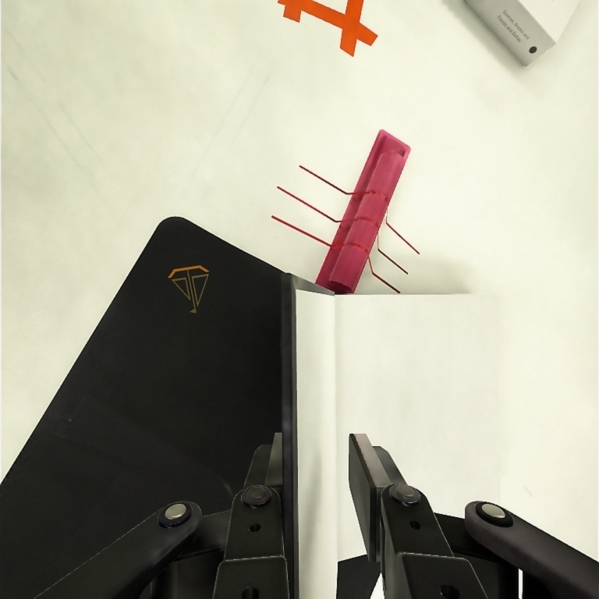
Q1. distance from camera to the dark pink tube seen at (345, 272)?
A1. Relative to the camera, the dark pink tube seen at (345, 272) sits at a depth of 304 mm.

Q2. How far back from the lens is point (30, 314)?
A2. The z-distance from the camera to point (30, 314) is 259 mm.

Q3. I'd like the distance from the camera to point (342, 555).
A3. The range from the camera to point (342, 555) is 267 mm.

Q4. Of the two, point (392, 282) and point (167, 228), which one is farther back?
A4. Ranking point (392, 282) and point (167, 228) by depth, the farther comes out as point (392, 282).

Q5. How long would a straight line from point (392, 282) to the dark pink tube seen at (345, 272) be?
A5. The Euclidean distance from point (392, 282) to the dark pink tube seen at (345, 272) measures 75 mm.

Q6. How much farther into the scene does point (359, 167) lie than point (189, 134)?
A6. Taking point (189, 134) as the reference, point (359, 167) is farther away by 46 mm.

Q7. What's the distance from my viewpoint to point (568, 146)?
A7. The camera depth at point (568, 146) is 423 mm.

